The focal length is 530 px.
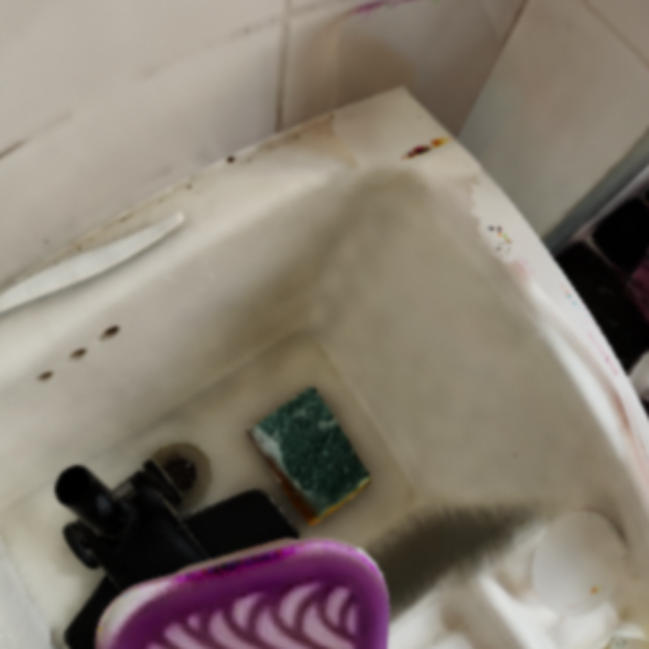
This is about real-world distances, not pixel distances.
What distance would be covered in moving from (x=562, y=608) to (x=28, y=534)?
0.49 metres

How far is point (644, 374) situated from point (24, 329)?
1.598 ft

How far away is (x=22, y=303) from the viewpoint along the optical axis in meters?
0.26

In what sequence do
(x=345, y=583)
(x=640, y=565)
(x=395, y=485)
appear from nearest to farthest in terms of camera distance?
(x=345, y=583) → (x=640, y=565) → (x=395, y=485)

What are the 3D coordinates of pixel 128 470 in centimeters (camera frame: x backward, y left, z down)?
(-49.6, 20.0, 14.6)

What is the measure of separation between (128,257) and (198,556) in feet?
0.97

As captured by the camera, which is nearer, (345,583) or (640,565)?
(345,583)

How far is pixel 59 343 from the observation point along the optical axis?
261 millimetres

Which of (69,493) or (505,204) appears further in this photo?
(69,493)

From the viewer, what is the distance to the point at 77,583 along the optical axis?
435 mm

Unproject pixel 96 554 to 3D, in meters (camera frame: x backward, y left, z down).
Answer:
(-0.413, 0.206, 0.205)

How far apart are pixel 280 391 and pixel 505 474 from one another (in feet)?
0.81

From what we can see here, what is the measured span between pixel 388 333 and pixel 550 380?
167 millimetres

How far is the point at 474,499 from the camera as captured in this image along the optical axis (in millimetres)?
432

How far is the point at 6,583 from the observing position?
404 millimetres

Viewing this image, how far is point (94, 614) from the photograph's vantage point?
0.40 m

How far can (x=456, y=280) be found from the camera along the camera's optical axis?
34.0 cm

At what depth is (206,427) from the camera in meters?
0.52

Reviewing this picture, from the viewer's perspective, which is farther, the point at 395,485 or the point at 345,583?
the point at 395,485

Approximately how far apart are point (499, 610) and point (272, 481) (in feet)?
0.91

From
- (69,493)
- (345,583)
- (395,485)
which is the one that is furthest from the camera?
(395,485)

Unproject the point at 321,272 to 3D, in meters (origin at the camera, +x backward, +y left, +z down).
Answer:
(-0.432, 0.002, -0.042)

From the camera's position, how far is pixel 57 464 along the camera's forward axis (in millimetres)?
429
